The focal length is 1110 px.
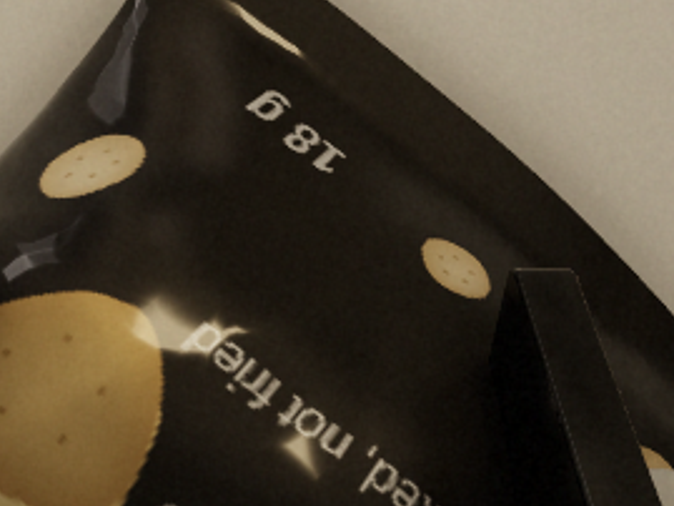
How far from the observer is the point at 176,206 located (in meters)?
0.142

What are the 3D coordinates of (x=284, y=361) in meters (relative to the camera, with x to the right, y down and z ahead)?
(-0.006, 0.013, 0.133)

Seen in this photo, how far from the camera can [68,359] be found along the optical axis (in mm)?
128

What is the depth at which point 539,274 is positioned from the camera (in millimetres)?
132

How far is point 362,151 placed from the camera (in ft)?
0.540

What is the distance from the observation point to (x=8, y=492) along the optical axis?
12.5cm

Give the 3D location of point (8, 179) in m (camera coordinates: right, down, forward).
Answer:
(-0.045, -0.010, 0.149)

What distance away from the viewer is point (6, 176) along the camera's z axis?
0.493 ft

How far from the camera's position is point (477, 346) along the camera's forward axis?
14.5 cm

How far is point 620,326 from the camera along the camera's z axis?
6.64 inches

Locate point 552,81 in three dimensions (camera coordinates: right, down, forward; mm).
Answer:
(37, -30, 196)

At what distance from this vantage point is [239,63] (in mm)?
166
